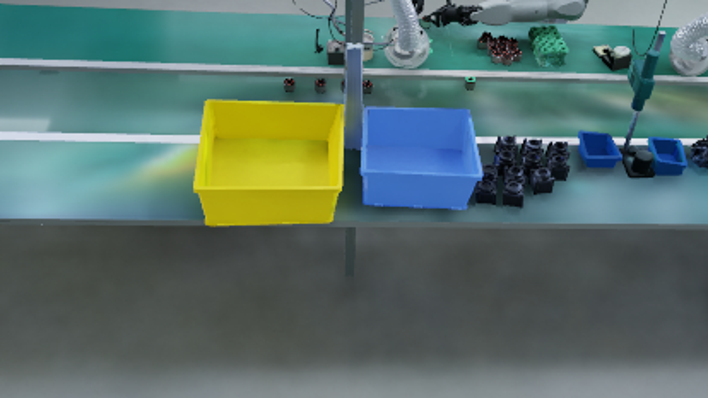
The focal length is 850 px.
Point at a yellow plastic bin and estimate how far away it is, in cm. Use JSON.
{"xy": [245, 151], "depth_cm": 297.3}
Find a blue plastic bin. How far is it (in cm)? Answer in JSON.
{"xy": [401, 163], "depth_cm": 304.8}
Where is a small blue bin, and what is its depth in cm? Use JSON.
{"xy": [590, 142], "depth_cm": 318.5}
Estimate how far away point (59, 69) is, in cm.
328.0
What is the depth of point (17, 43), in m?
3.353
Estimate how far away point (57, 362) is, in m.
3.201
